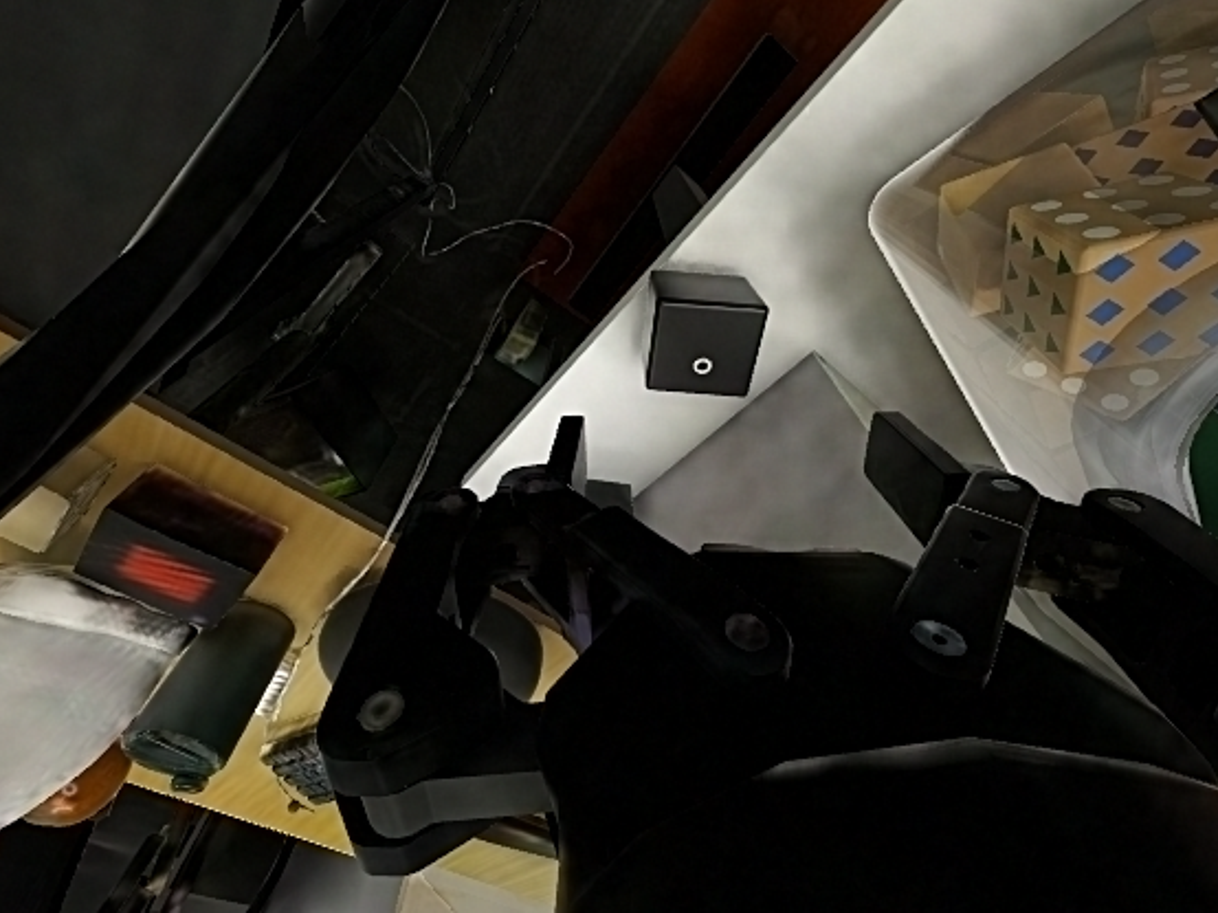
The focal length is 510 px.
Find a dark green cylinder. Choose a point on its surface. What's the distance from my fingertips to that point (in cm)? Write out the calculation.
Where the fingertips would meet: pixel (719, 424), depth ≈ 17.0 cm
Dark green cylinder: pixel (187, 727), depth ≈ 41.6 cm
Ahead = object depth − fingertip depth = 41.6 − 17.0 = 24.6 cm
Right of the fingertips ≈ -37.1 cm
Down from the fingertips ≈ 26.8 cm
Straight-line distance = √(ahead² + right² + down²) = √(24.6² + (-37.1)² + 26.8²) = 52.0 cm
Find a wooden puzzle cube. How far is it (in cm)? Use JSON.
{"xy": [1104, 225], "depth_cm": 18.8}
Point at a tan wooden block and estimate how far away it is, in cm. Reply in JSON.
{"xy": [977, 183], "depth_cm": 26.7}
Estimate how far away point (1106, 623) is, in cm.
10.1
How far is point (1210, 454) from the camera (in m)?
0.250
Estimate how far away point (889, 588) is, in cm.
8.5
